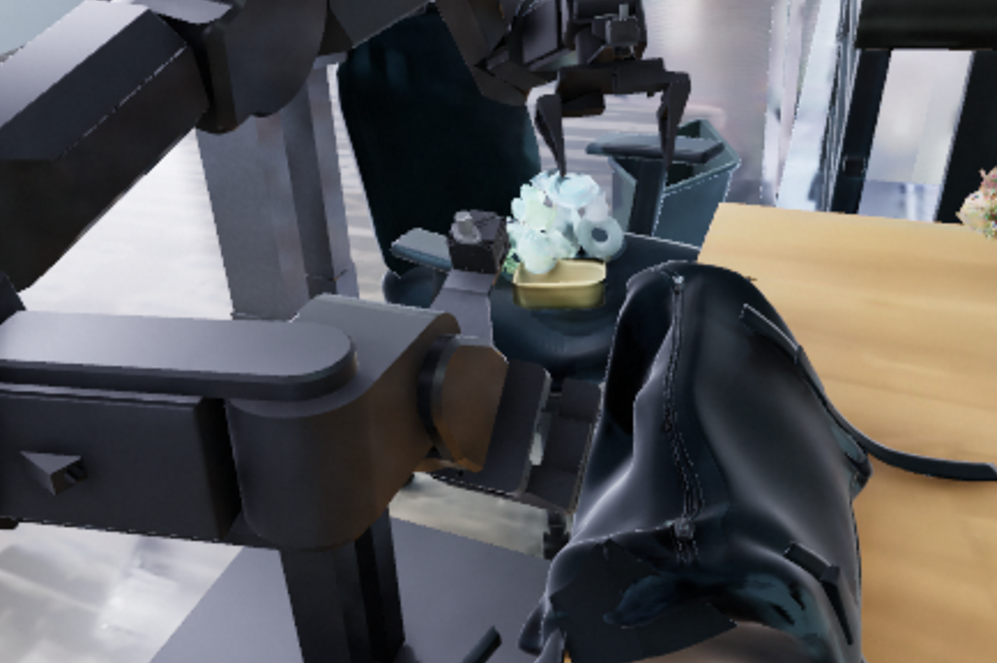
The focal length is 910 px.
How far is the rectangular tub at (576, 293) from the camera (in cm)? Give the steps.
Physical span ≈ 17.0 cm
Edge pixels: (511, 284), (604, 284)
Apparent span = 604 − 511 = 93 px
Depth = focal length × physical span / apparent span = 910 × 17.0 / 93 = 166.3 cm
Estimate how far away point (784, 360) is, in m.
0.788
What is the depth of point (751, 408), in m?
0.710
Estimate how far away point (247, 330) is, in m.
0.343
